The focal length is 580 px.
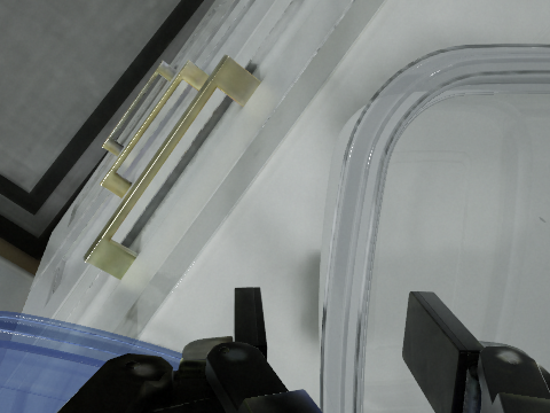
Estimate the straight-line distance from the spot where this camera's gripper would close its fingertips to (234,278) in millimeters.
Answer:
58

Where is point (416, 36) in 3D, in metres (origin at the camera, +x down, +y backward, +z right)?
(-0.062, -0.214, 0.052)

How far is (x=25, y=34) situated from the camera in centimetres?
101.6

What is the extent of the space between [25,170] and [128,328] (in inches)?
36.98

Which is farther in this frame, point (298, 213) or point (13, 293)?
point (13, 293)

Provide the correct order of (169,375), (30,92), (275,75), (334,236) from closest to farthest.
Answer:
(169,375)
(334,236)
(275,75)
(30,92)

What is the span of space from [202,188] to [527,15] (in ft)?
0.531

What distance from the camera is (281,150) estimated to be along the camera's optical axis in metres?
0.211

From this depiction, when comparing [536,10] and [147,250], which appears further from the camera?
[147,250]

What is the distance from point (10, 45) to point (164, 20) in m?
0.276

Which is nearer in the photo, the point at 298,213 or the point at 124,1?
the point at 298,213

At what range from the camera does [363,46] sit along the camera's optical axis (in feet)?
0.687

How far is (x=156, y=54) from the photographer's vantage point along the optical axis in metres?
1.079

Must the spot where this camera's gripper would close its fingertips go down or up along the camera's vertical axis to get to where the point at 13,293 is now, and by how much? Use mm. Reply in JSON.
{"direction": "down", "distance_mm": 97}

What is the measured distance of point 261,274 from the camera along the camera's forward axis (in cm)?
22.0

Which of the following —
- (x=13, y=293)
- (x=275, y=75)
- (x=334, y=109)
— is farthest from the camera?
(x=13, y=293)

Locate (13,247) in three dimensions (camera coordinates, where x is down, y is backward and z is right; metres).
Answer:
(0.078, -1.100, -0.505)

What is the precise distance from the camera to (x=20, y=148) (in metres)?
1.056

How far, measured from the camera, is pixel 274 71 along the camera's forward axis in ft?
1.012

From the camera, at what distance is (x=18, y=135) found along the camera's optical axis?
1.051m

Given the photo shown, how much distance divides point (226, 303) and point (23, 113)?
95.8cm

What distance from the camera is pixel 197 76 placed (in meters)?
0.562

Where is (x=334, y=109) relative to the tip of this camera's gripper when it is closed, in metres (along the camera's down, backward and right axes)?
(-0.070, -0.043, 0.006)

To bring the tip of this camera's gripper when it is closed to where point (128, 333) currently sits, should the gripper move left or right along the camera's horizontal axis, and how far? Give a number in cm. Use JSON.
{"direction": "left", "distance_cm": 7.3}

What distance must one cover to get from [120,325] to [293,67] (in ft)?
0.473

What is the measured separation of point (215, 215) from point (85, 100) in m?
0.927

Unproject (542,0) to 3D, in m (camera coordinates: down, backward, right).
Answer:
(-0.078, -0.223, 0.101)
